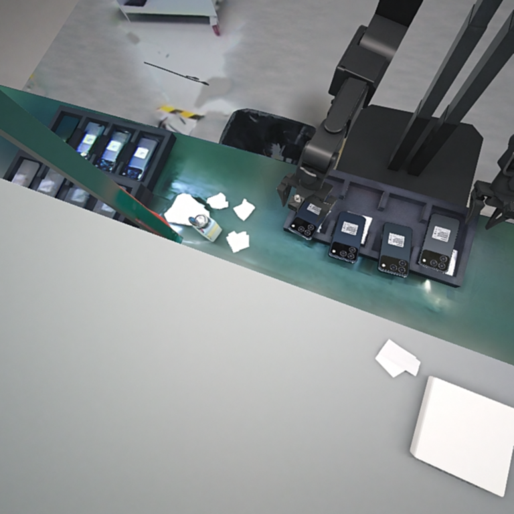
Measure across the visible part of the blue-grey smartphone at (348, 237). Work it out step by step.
True size ≈ 7.8 cm
Opposite edges: (333, 233), (361, 241)
Size in pixels = √((361 − 333)² + (241 − 233)²) = 29 px
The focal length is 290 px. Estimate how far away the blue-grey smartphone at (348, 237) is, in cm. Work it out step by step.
Depth = focal length × true size ÷ size in pixels = 290 × 7.8 ÷ 29 = 78.0 cm
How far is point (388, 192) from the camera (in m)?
0.819
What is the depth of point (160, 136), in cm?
98.8
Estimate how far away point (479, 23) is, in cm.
72.3
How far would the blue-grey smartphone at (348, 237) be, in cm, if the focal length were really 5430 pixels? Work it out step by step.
Depth = focal length × true size ÷ size in pixels = 5430 × 7.8 ÷ 29 = 1460.5 cm
